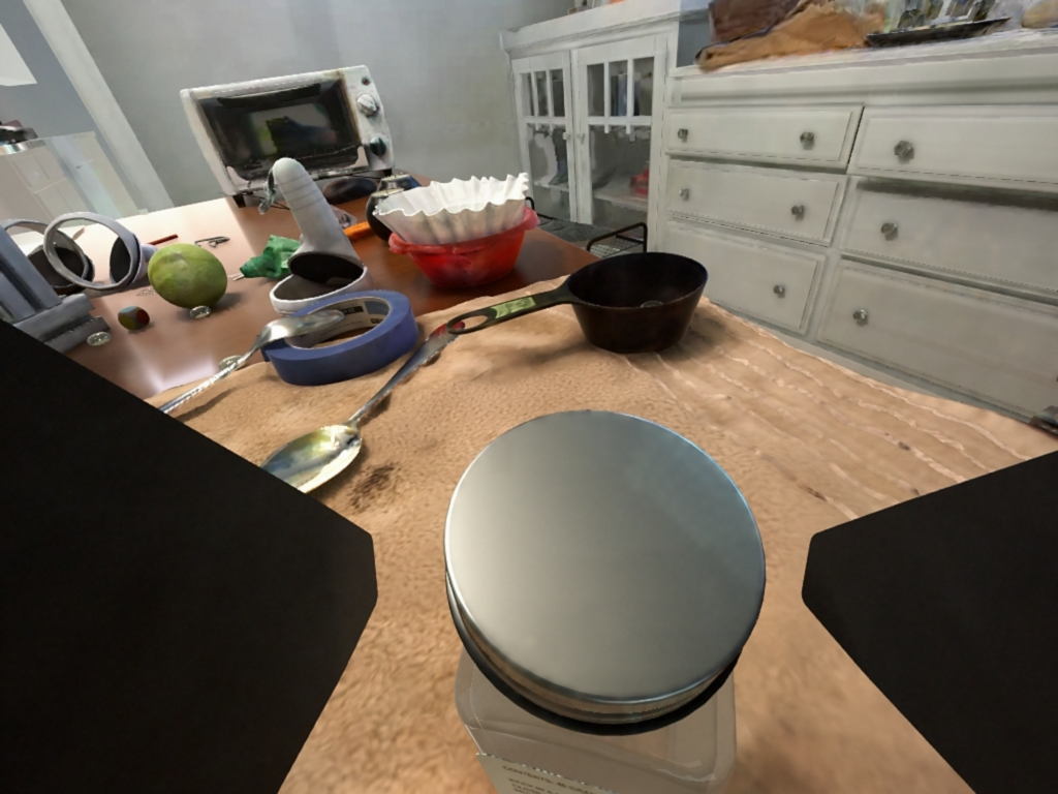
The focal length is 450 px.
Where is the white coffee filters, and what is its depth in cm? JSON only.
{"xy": [433, 220], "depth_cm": 36.2}
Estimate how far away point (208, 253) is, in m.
0.457
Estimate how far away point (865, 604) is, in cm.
5.7
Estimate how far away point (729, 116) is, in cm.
138.9
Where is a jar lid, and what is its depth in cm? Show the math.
Position in the image: (557, 568)
Edges: (450, 498), (745, 642)
Size in pixels = √((745 - 450)² + (642 - 498)²) = 328 px
Physical size ≈ 3.9 cm
Depth = focal length · physical size / size in pixels = 450 · 3.9 / 328 = 5.4 cm
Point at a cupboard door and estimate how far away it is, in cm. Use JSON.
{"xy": [655, 57], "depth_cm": 158.1}
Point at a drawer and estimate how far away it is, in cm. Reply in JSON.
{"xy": [1019, 134], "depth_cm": 87.2}
